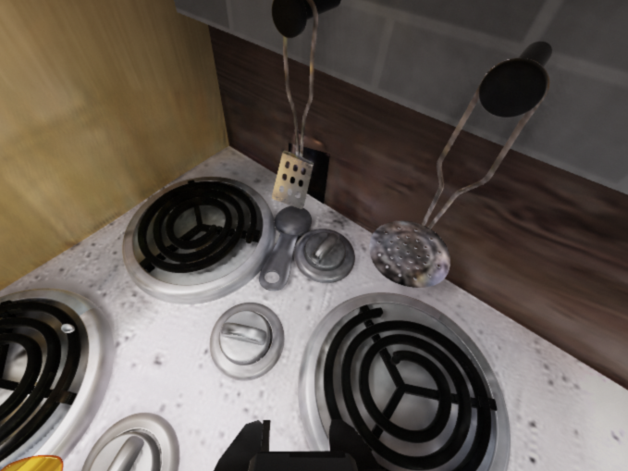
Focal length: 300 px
Q1. Which vertical way does the arm shift, in its camera's picture, to aim straight at the grey spoon at (289, 223)?
[1] down
[2] up
A1. 2

Q2. How far is the grey spoon at (289, 223) displaced sideways from the gripper fingers?
A2. Left: 0.7 centimetres

Q3. Do I correct left or right to get aligned with the silver skimmer ladle at (420, 251)?
[1] right
[2] left
A3. 1

Q4. Check which is nearer my gripper tips — the slotted spatula at (288, 200) or the spot at pixel (27, 273).
[1] the spot at pixel (27, 273)
[2] the slotted spatula at (288, 200)
A4. 2

Q5. Distance, please: fingertips to the stove knob at (326, 251).
[1] 26.0 centimetres
[2] 95.6 centimetres
[3] 49.9 centimetres
[4] 13.6 centimetres
A5. 4

Q6. Up or down in my own frame, to aim at the silver skimmer ladle at (420, 251)?
[1] up
[2] down
A6. 1

Q7. With respect to the TCP, which is closer, the spot at pixel (351, 323) or the spot at pixel (114, 5)?
[1] the spot at pixel (114, 5)
[2] the spot at pixel (351, 323)
A7. 2

